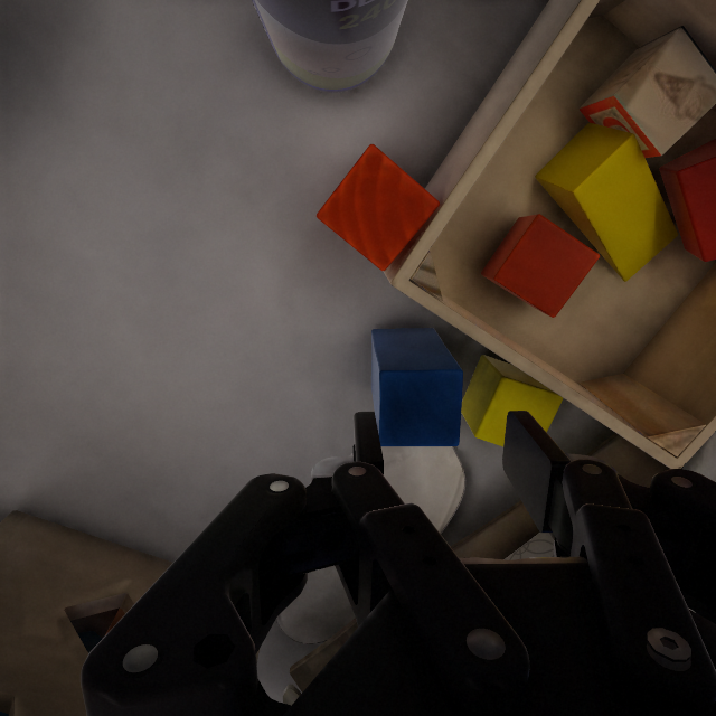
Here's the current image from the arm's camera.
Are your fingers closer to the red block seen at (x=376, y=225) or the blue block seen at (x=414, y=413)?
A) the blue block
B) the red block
A)
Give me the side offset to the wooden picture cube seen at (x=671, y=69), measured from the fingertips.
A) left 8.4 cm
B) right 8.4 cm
B)
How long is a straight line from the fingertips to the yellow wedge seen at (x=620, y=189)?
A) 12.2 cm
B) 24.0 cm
A)
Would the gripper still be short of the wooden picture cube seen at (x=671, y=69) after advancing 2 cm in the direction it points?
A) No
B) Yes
B)
